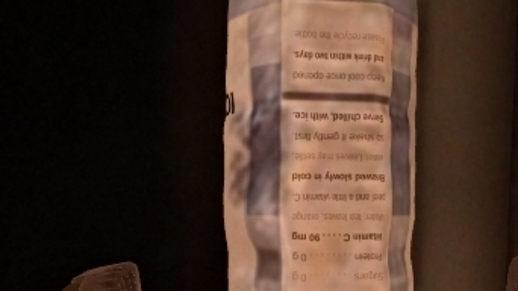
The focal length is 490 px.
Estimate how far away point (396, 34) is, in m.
0.147
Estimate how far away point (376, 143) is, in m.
0.142
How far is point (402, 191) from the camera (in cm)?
15.0
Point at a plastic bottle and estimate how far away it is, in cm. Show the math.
Position in the image: (346, 159)
Endpoints: (224, 212), (414, 214)
Size in the image = √((414 - 224)² + (214 - 212)²) = 190 px
True size ≈ 6.0 cm
Depth = focal length × true size / size in the image = 490 × 6.0 / 190 = 15.5 cm
